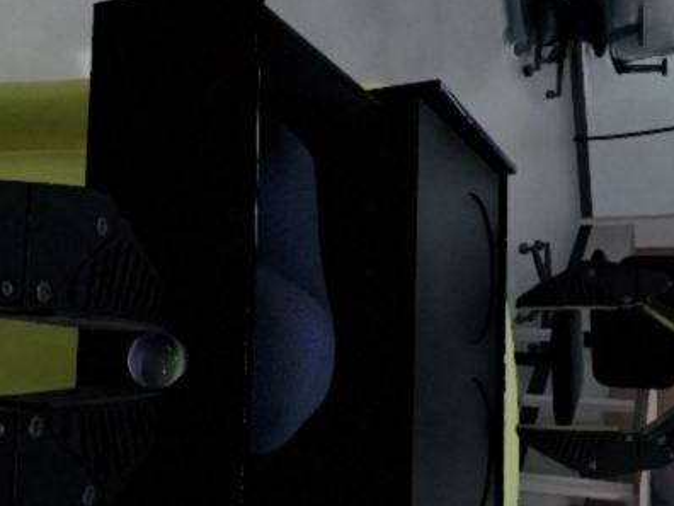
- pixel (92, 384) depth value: 22.0 cm
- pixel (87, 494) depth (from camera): 15.4 cm
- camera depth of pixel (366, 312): 32.3 cm
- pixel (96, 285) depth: 16.0 cm
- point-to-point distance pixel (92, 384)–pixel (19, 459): 9.2 cm
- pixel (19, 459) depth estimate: 13.0 cm
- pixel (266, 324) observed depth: 21.4 cm
